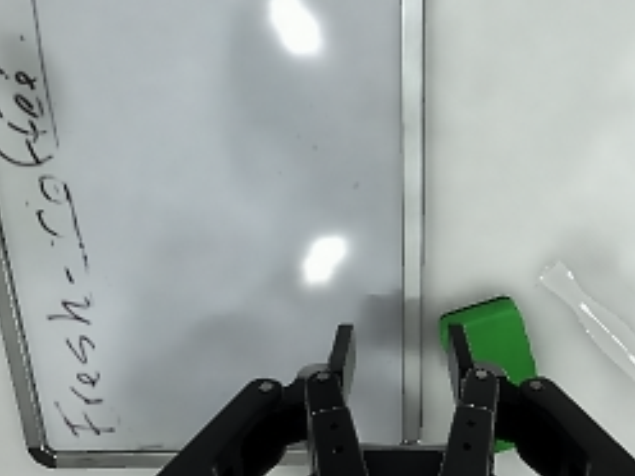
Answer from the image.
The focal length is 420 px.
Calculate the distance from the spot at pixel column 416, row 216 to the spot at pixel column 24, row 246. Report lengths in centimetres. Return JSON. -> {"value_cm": 25.4}
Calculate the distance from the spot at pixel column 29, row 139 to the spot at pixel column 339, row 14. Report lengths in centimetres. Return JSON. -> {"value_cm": 20.6}
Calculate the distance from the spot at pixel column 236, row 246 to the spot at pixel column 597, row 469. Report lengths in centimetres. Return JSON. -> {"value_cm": 23.0}
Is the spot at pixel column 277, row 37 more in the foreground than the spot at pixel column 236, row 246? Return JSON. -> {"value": true}
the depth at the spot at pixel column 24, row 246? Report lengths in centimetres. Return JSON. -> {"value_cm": 32.2}
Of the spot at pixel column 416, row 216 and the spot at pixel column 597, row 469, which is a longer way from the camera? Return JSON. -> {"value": "spot at pixel column 416, row 216"}
